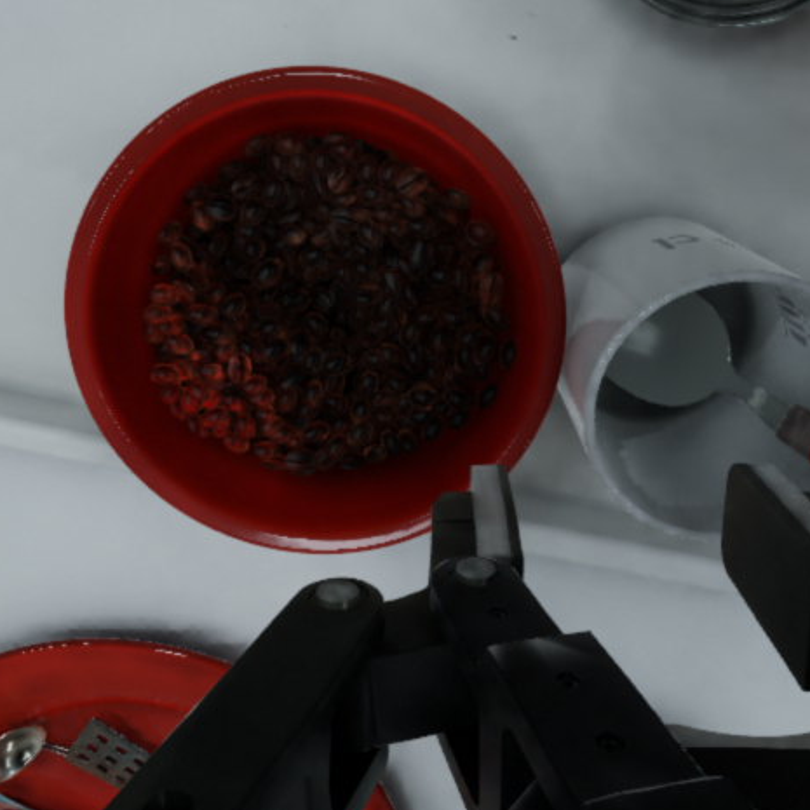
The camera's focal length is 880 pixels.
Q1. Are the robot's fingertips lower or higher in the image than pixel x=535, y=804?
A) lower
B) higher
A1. B

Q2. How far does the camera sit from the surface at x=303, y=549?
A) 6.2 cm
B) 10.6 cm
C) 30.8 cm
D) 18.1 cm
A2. C

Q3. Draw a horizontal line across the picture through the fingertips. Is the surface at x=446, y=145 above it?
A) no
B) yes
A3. B

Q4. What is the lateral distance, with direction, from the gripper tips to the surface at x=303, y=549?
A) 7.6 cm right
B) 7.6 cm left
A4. B

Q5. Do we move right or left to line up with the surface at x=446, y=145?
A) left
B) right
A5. A

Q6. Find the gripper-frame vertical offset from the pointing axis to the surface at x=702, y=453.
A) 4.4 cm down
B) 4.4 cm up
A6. A

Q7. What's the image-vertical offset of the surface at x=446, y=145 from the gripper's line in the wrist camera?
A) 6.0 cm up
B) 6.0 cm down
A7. A

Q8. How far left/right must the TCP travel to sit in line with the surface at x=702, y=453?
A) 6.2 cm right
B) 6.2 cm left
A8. A

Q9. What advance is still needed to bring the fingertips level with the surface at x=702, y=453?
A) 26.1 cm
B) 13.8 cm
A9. B

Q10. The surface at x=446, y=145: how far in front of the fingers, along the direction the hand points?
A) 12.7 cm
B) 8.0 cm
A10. A

